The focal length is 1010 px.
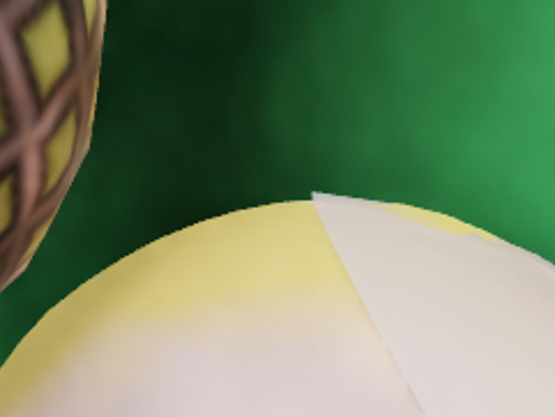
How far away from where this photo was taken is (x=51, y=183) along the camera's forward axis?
0.081 m

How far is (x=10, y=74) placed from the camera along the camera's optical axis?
70 mm

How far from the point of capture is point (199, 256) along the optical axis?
0.321 ft

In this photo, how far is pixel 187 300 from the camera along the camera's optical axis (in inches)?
3.60

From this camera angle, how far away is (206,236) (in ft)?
0.336

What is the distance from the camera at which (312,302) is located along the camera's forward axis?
88 millimetres

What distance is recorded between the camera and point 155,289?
0.312 feet

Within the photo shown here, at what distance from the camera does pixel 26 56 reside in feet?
0.236

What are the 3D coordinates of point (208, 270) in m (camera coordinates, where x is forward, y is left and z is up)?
(0.095, 0.007, -0.006)

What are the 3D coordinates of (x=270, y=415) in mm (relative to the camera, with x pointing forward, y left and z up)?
(82, 1, -17)

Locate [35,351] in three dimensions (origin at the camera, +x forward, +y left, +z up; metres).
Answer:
(0.098, 0.024, -0.014)

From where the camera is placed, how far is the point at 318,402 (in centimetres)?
8.2
